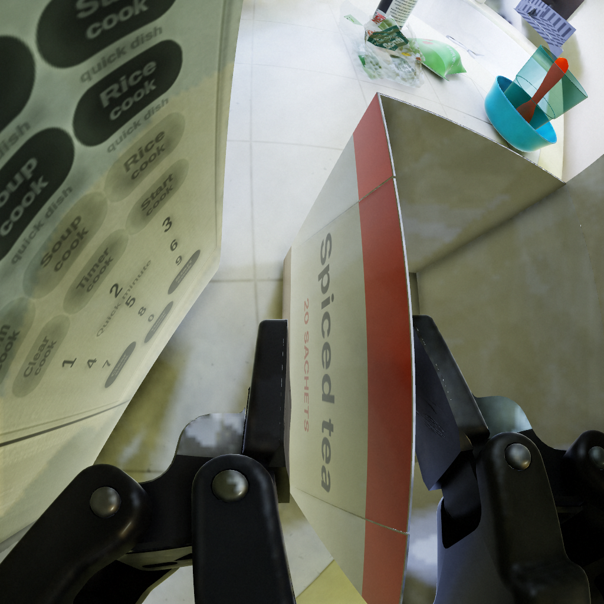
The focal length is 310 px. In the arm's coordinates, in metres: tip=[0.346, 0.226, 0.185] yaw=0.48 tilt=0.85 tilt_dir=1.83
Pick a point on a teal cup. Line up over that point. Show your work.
Teal cup: at (534, 84)
Where the gripper would land: (279, 362)
Error right in the image ≈ 0.276 m
Error up in the image ≈ 0.296 m
Image right, in the arm's axes = (cos(yaw), sin(yaw)) = (cos(0.48), sin(0.48)) = (0.887, 0.462)
Image up, in the arm's axes = (-sin(yaw), cos(yaw)) = (-0.462, 0.887)
Move = error right * image right + error up * image up = 0.276 * (0.887, 0.462) + 0.296 * (-0.462, 0.887) = (0.108, 0.390) m
Goal = tip + move = (0.346, 0.226) + (0.108, 0.390) = (0.454, 0.616) m
Distance to move = sqrt(0.108^2 + 0.390^2) = 0.405 m
Lined up before moving (within 0.02 m)? 0.405 >= 0.02, so no
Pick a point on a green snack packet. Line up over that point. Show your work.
Green snack packet: at (443, 59)
Where the gripper would land: (279, 362)
Error right in the image ≈ 0.202 m
Error up in the image ≈ 0.374 m
Image right, in the arm's axes = (cos(yaw), sin(yaw)) = (cos(0.48), sin(0.48)) = (0.887, 0.462)
Image up, in the arm's axes = (-sin(yaw), cos(yaw)) = (-0.462, 0.887)
Move = error right * image right + error up * image up = 0.202 * (0.887, 0.462) + 0.374 * (-0.462, 0.887) = (0.006, 0.425) m
Goal = tip + move = (0.346, 0.226) + (0.006, 0.425) = (0.352, 0.651) m
Distance to move = sqrt(0.006^2 + 0.425^2) = 0.425 m
Lined up before moving (within 0.02 m)? 0.425 >= 0.02, so no
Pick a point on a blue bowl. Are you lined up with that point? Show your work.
Blue bowl: at (514, 124)
Where the gripper would land: (279, 362)
Error right in the image ≈ 0.270 m
Error up in the image ≈ 0.264 m
Image right, in the arm's axes = (cos(yaw), sin(yaw)) = (cos(0.48), sin(0.48)) = (0.887, 0.462)
Image up, in the arm's axes = (-sin(yaw), cos(yaw)) = (-0.462, 0.887)
Move = error right * image right + error up * image up = 0.270 * (0.887, 0.462) + 0.264 * (-0.462, 0.887) = (0.118, 0.359) m
Goal = tip + move = (0.346, 0.226) + (0.118, 0.359) = (0.464, 0.585) m
Distance to move = sqrt(0.118^2 + 0.359^2) = 0.378 m
Lined up (within 0.02 m)? 0.378 >= 0.02, so no
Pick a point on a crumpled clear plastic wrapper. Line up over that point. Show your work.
Crumpled clear plastic wrapper: at (378, 54)
Where the gripper would land: (279, 362)
Error right in the image ≈ 0.096 m
Error up in the image ≈ 0.316 m
Image right, in the arm's axes = (cos(yaw), sin(yaw)) = (cos(0.48), sin(0.48)) = (0.887, 0.462)
Image up, in the arm's axes = (-sin(yaw), cos(yaw)) = (-0.462, 0.887)
Move = error right * image right + error up * image up = 0.096 * (0.887, 0.462) + 0.316 * (-0.462, 0.887) = (-0.061, 0.325) m
Goal = tip + move = (0.346, 0.226) + (-0.061, 0.325) = (0.285, 0.551) m
Distance to move = sqrt((-0.061)^2 + 0.325^2) = 0.331 m
Lined up before moving (within 0.02 m)? 0.331 >= 0.02, so no
